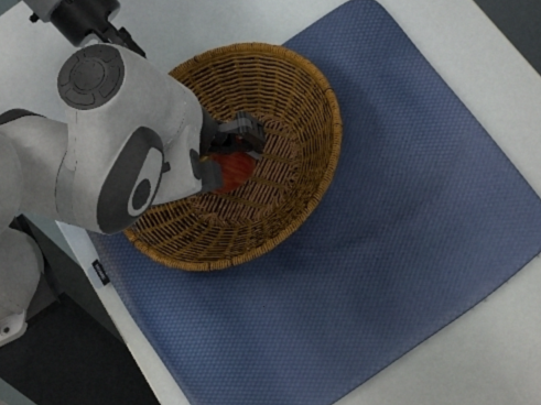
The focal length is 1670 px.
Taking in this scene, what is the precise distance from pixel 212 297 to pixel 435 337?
0.27 meters

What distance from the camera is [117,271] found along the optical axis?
6.326ft

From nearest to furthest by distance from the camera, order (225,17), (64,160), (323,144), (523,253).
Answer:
(64,160)
(523,253)
(323,144)
(225,17)

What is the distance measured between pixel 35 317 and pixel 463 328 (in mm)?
566

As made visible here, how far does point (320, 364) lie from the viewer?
1776 mm

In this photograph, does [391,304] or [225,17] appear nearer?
[391,304]

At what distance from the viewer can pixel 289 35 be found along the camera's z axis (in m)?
2.00

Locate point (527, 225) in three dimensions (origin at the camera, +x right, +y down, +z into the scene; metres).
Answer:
(0.269, 0.024, 1.761)

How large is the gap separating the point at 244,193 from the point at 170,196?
0.705 feet

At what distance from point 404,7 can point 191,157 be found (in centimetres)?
39.8

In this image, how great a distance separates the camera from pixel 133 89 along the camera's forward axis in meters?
1.59

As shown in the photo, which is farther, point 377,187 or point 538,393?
point 377,187

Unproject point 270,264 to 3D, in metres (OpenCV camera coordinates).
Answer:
(0.000, 0.069, 1.856)

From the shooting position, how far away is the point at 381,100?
1901mm

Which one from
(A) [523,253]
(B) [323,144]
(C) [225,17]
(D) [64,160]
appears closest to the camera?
(D) [64,160]

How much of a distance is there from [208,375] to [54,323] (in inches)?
13.16

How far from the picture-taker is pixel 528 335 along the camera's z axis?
1710 millimetres

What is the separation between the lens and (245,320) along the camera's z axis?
1835mm

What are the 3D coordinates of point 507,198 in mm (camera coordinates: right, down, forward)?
(252, -4, 1784)

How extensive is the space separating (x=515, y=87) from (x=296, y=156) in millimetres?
256

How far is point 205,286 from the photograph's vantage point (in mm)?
1874

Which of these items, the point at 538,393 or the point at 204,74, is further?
the point at 204,74

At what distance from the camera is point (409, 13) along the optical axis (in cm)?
195.0
